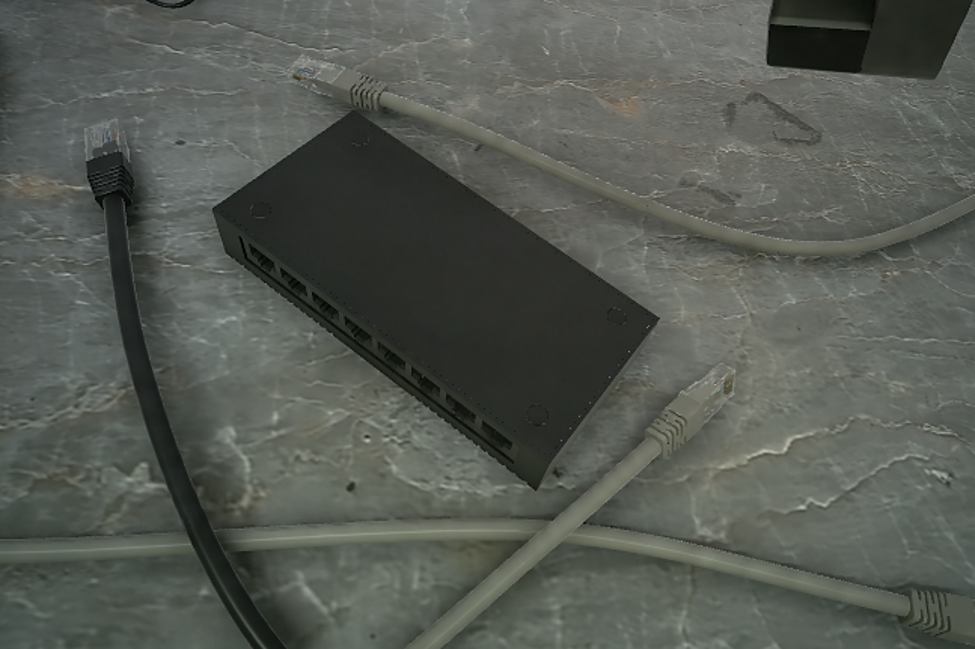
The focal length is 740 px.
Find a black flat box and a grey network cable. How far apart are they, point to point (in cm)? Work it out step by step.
Black flat box: at (522, 348), depth ≈ 23.8 cm
Grey network cable: at (335, 88), depth ≈ 31.1 cm
Difference in the image plane ≈ 13.2 cm
Depth difference = 31.1 − 23.8 = 7.3 cm
Total distance = √(difference in the image plane² + depth difference²) = √(13.2² + 7.3²) = 15.1 cm
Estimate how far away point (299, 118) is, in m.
0.309
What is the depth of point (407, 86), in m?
0.330
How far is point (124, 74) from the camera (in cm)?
30.5
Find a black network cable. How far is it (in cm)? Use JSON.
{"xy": [106, 163], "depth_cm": 26.5}
